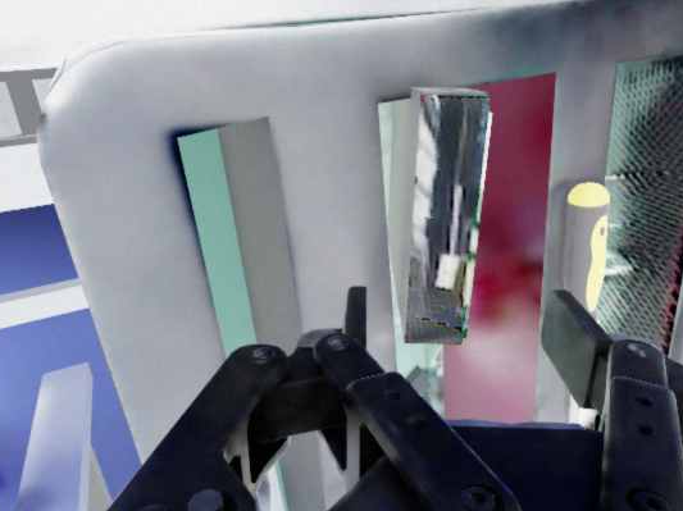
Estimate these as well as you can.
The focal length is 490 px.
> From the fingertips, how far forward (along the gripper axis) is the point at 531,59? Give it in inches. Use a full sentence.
In the pointing direction, the distance still to close between the jaws and the point at 531,59 is 3.5 inches.
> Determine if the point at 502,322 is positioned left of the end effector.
No
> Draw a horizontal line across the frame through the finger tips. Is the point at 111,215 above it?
Yes.
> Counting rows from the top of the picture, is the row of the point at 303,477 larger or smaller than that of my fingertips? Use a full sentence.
The row number is larger for the point at 303,477.
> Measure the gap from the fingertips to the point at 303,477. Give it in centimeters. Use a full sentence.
Right now, the point at 303,477 is 17.5 centimeters from the gripper tips.
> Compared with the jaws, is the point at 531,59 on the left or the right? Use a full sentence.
To bring the tool in line with the point at 531,59, nudge it right.
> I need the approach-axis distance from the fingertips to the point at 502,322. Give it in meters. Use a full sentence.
Depth-wise, along the approach, the point at 502,322 lies in front of the fingers by 0.130 meters.
